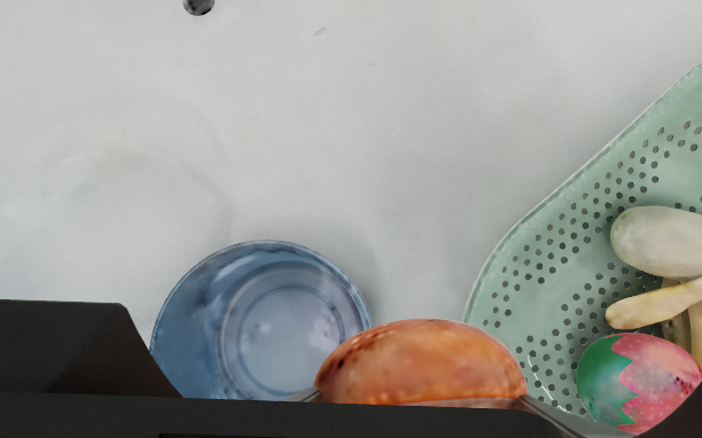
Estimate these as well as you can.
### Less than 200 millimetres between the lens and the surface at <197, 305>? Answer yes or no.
no

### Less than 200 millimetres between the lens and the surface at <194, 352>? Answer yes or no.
no

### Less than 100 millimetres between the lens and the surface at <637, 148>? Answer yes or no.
no

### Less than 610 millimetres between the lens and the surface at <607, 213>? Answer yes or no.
yes

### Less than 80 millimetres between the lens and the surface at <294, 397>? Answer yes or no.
no

